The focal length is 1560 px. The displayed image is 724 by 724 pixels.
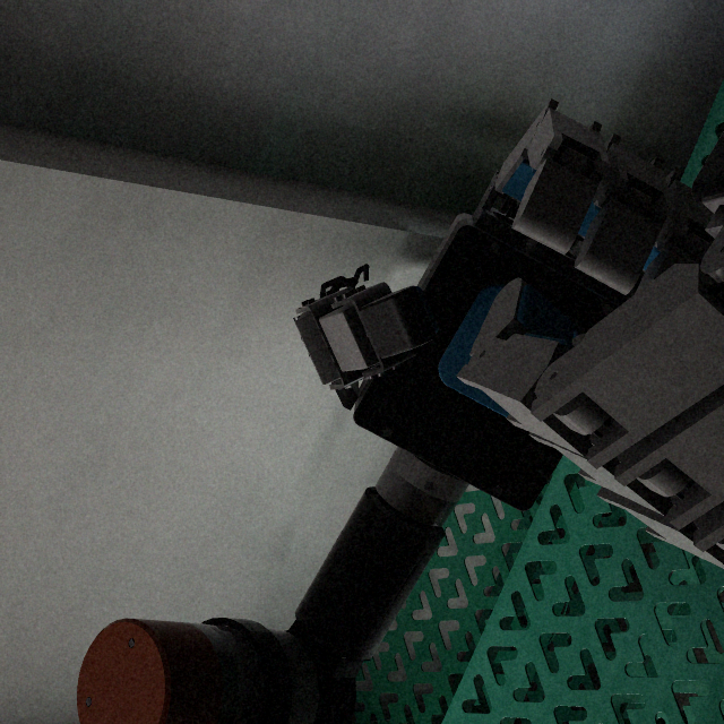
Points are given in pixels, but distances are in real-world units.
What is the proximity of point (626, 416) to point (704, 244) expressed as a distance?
0.250m

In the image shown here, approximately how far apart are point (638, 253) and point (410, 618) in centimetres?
78.8

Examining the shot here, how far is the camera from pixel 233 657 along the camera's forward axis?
0.753 metres

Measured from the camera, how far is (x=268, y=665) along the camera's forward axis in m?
0.762

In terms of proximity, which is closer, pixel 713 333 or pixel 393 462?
pixel 713 333

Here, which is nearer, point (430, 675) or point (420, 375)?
point (420, 375)

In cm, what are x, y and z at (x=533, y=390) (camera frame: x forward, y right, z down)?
(44.1, 4.9, 0.8)

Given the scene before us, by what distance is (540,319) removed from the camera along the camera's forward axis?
496mm

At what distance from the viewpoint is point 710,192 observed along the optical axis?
0.419 meters

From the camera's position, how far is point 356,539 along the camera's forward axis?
783 millimetres

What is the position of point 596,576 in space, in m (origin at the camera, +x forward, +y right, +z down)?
(1.461, 0.221, 0.201)

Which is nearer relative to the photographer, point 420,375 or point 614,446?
point 614,446

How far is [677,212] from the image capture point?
2.179 feet

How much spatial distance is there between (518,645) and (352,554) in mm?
253

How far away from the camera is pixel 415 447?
767 millimetres

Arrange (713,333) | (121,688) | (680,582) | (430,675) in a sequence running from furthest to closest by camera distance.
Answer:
(430,675) → (680,582) → (121,688) → (713,333)

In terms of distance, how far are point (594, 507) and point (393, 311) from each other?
359mm

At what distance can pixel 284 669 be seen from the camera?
76.9 centimetres

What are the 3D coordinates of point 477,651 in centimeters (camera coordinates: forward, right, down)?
(102.2, 7.6, 19.0)

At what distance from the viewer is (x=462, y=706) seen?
1029 mm

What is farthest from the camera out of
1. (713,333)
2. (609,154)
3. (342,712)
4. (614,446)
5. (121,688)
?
(342,712)
